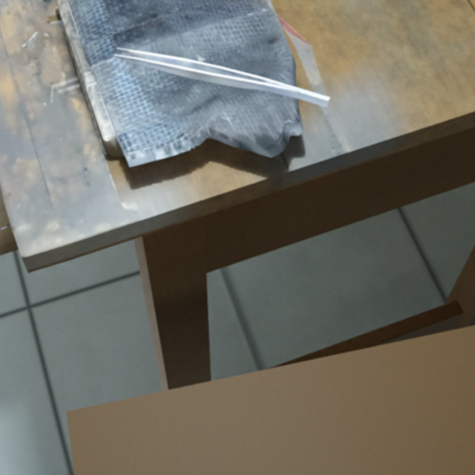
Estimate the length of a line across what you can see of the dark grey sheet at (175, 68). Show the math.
True size ~ 13.8 cm
Opposite edges: (102, 97), (282, 28)
Size in pixels = sqrt((282 - 102)**2 + (97 - 28)**2) = 193 px
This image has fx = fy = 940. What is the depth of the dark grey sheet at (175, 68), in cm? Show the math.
Distance from the camera = focal length * true size / size in pixels = 940 * 13.8 / 193 = 67.2 cm
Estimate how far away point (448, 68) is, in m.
0.71
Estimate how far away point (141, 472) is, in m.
0.56
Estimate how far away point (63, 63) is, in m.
0.71
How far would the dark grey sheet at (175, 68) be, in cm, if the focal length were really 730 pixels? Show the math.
Distance from the camera = focal length * true size / size in pixels = 730 * 13.8 / 193 = 52.2 cm
